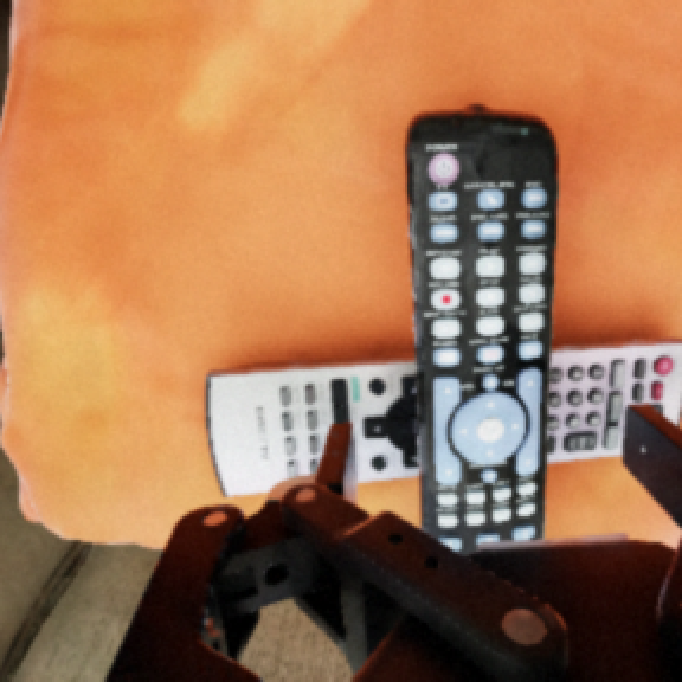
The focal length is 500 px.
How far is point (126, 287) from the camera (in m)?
0.187
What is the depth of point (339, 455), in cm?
13.3
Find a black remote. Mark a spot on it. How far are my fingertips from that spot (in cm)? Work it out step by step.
Where the fingertips would meet: at (482, 422), depth ≈ 17.1 cm
Black remote: at (498, 285), depth ≈ 15.7 cm
Ahead = object depth − fingertip depth = 15.7 − 17.1 = -1.4 cm
Right of the fingertips ≈ 0.3 cm
Down from the fingertips ≈ -4.5 cm
Distance = √(ahead² + right² + down²) = √((-1.4)² + 0.3² + (-4.5)²) = 4.7 cm
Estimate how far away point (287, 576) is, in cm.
10.8
